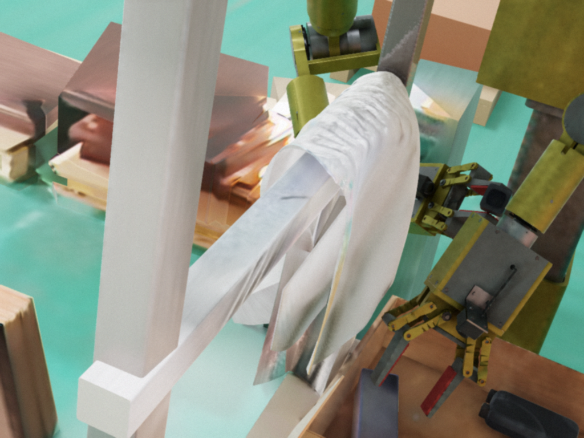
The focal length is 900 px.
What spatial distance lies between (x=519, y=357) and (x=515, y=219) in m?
0.214

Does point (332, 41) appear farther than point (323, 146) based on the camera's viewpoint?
Yes

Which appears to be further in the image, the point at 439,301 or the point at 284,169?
the point at 439,301

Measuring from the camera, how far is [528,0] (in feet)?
3.835

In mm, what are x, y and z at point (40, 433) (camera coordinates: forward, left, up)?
(1918, 536, -457)

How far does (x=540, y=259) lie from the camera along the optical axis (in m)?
0.936

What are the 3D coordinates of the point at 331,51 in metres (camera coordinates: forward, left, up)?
(1.520, -0.067, 0.283)

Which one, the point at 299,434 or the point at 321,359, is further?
the point at 321,359

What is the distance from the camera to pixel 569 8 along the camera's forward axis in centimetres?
115.5

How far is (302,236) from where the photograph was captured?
98.2 centimetres

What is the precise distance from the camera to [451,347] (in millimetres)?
1111

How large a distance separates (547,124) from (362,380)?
47.7cm

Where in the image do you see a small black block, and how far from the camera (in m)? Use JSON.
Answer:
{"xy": [501, 195], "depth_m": 1.100}

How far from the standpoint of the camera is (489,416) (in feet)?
3.463

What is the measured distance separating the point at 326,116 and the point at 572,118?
277 mm

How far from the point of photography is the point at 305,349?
107.2cm

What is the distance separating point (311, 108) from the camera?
1443 mm

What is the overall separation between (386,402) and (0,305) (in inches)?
36.22
